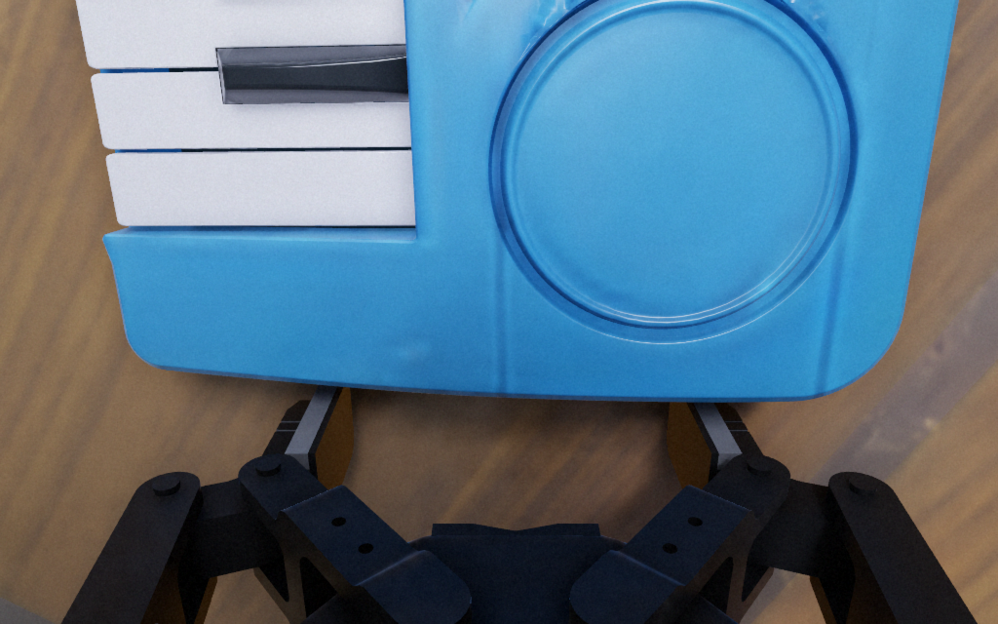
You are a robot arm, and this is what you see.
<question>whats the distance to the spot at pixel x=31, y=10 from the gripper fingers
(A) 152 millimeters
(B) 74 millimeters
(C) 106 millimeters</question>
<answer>A</answer>
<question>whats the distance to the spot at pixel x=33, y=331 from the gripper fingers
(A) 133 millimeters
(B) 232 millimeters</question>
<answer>A</answer>
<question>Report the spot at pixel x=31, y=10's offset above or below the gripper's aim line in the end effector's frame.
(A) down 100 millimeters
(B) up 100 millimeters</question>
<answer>B</answer>
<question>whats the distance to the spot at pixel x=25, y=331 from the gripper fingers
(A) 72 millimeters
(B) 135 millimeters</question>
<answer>B</answer>
